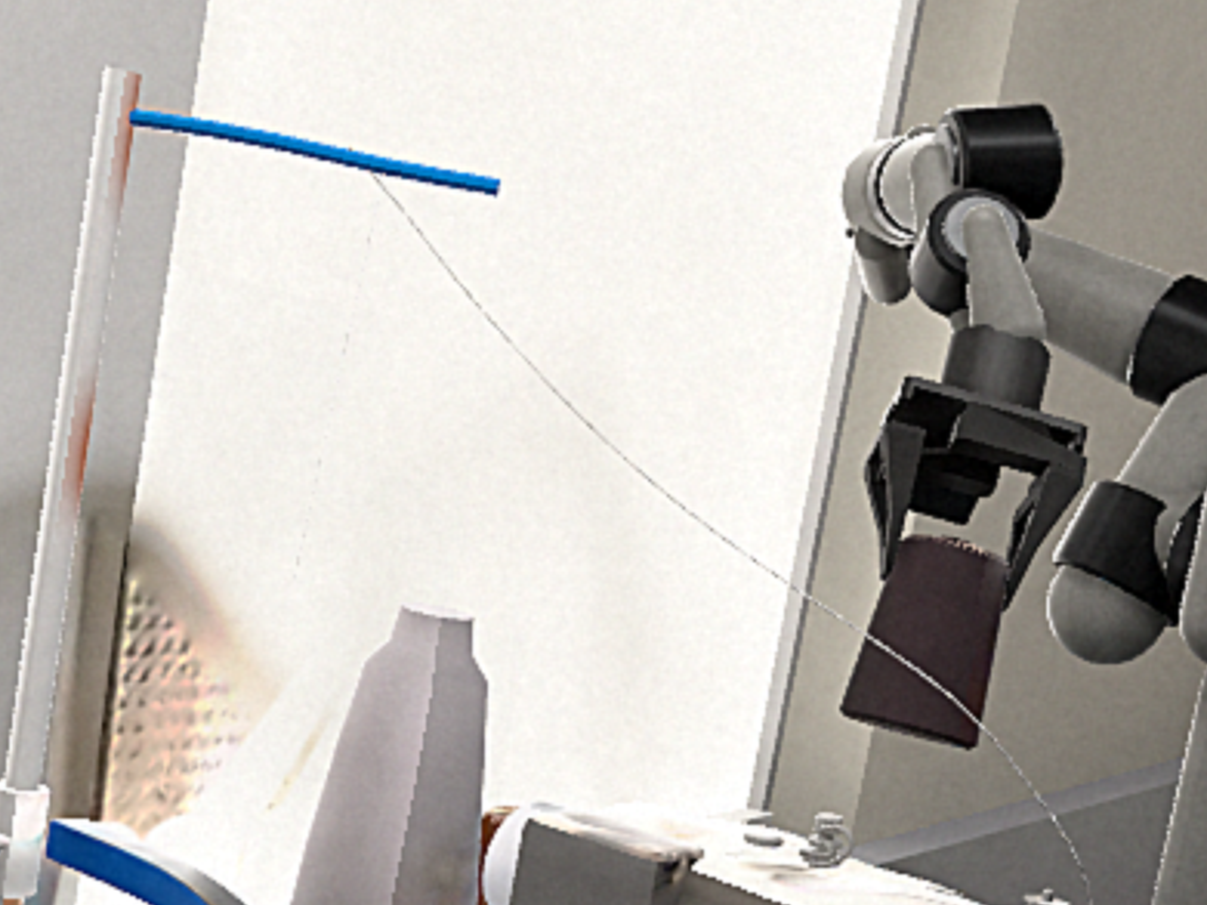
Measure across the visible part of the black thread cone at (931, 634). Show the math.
Real size ≈ 10.6 cm
Edge pixels: (906, 734), (956, 537)
Apparent size = √((956 − 906)² + (734 − 537)²) = 203 px
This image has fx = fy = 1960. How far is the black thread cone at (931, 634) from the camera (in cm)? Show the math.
Depth = focal length × real size / apparent size = 1960 × 10.6 / 203 = 102.3 cm
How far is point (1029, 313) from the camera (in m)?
1.053
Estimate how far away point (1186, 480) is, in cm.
126.5
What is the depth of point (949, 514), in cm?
115.2
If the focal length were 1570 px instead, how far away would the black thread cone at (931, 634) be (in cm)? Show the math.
Depth = focal length × real size / apparent size = 1570 × 10.6 / 203 = 82.0 cm
